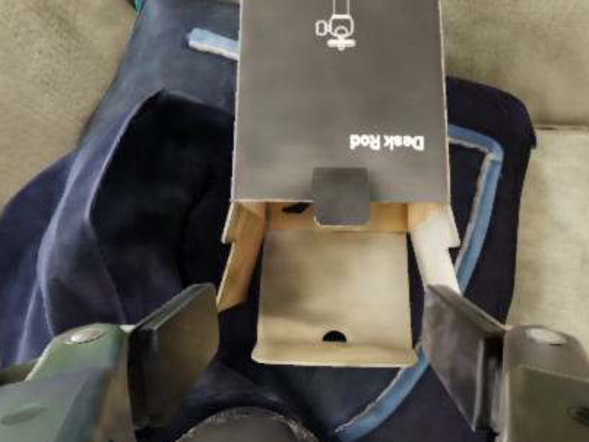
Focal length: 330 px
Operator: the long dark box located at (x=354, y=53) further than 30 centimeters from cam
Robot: No
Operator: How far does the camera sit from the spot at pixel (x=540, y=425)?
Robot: Its depth is about 2.6 centimeters.
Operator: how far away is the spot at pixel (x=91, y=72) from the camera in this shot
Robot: It's roughly 31.3 centimeters from the lens.
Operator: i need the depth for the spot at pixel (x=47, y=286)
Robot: It's 13.6 centimeters away.
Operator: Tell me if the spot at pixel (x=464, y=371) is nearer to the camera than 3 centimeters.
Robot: No
